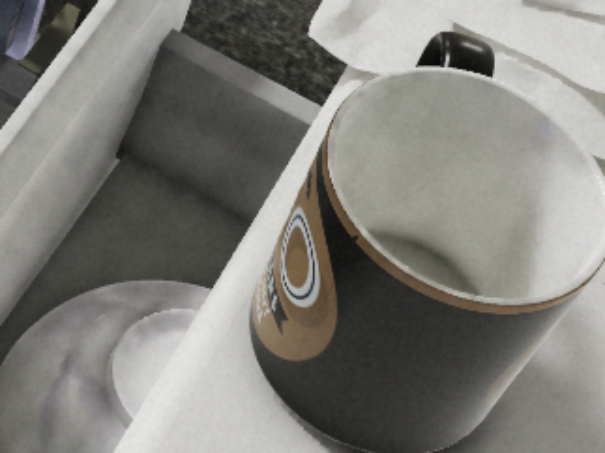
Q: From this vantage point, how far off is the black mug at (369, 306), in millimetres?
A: 561 mm.
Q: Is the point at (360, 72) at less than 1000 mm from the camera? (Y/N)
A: Y.
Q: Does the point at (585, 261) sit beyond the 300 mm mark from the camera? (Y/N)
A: Y.
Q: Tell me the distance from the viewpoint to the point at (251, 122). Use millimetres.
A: 895 mm.
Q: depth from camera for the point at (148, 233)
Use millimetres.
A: 900 mm.
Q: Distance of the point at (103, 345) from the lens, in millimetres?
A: 802 mm.
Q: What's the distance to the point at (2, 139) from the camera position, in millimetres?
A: 726 mm.
